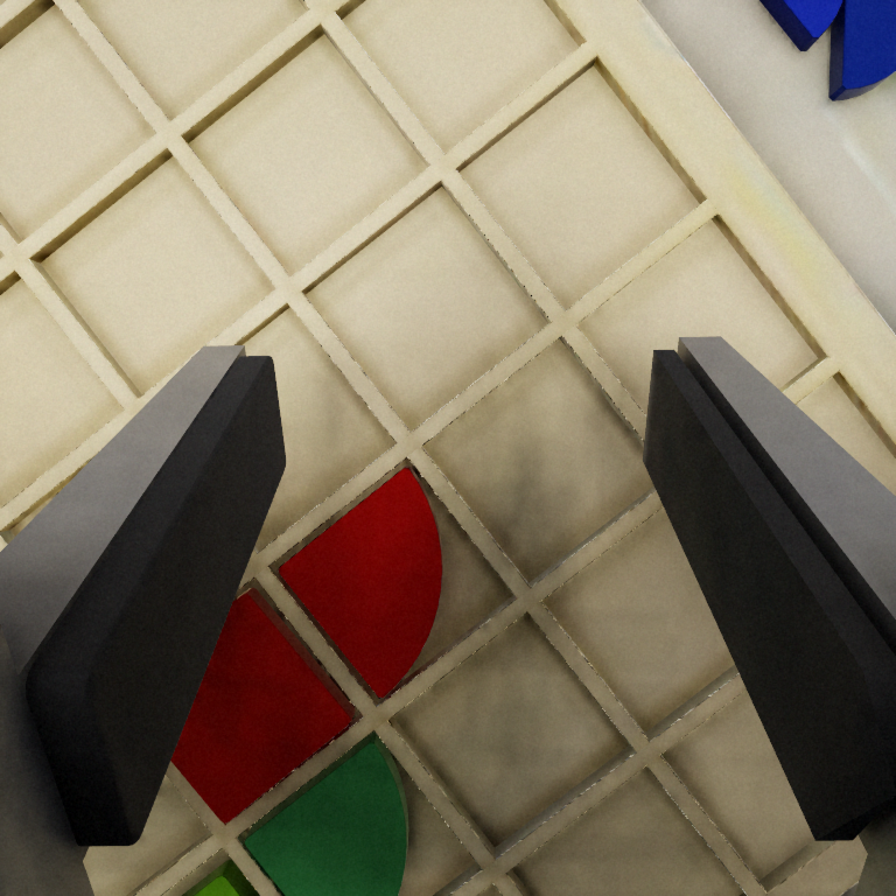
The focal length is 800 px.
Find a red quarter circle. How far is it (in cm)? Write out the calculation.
Pixel: (359, 560)
Endpoints: (328, 634), (442, 543)
Span in pixels = sqrt((442 - 328)**2 + (634 - 543)**2) = 146 px
True span ~ 2.1 cm
Distance from the camera = focal length * true span / span in pixels = 800 * 2.1 / 146 = 11.5 cm
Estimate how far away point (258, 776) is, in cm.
11.9
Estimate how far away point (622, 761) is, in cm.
12.0
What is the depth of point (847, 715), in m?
0.04
